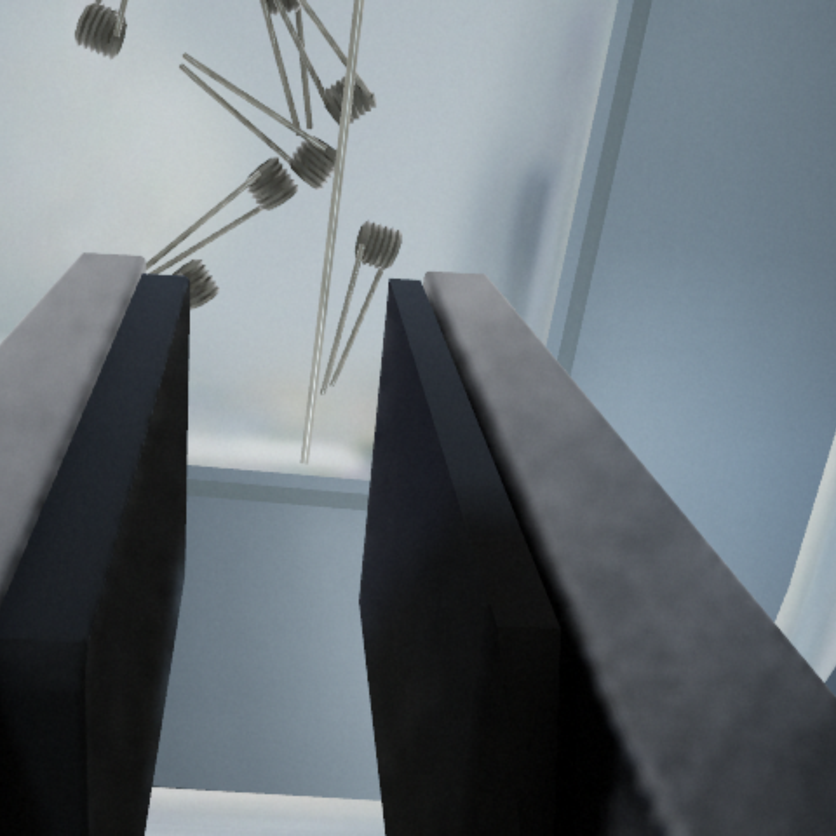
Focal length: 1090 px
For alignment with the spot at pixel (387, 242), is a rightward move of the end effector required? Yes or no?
Yes.
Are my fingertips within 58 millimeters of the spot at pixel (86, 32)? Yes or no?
Yes.
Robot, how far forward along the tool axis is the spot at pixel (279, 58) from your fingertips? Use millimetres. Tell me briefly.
34 millimeters or so.
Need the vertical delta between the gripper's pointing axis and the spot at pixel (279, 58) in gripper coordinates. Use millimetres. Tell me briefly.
21 millimeters up in the wrist view.
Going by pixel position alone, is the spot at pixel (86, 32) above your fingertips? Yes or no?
Yes.
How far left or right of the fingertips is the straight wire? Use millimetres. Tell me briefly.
Close to 3 millimeters right.
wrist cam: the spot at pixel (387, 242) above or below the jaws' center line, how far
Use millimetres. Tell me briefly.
Looks like 5 millimeters up.
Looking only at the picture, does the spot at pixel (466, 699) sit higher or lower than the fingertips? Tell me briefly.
In the picture, the spot at pixel (466, 699) appears lower than the fingertips.
